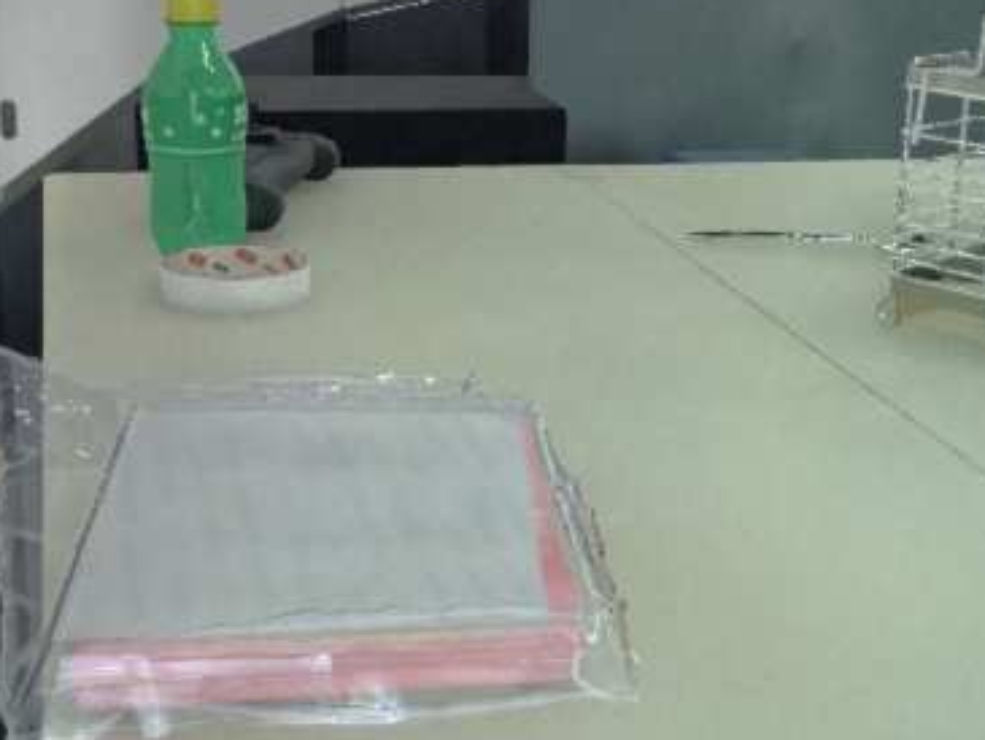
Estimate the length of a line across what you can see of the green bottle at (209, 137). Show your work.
Real size ≈ 5.8 cm
Endpoints: (146, 137), (244, 137)
Size in the image = 244 - 146 = 98 px
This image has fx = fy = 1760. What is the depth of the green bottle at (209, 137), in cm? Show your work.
Depth = focal length · real size / size in the image = 1760 · 5.8 / 98 = 104.2 cm
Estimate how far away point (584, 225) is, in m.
1.220
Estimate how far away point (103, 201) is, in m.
1.236
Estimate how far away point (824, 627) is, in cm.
62.3
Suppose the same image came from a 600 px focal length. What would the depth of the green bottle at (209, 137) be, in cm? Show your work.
Depth = focal length · real size / size in the image = 600 · 5.8 / 98 = 35.5 cm
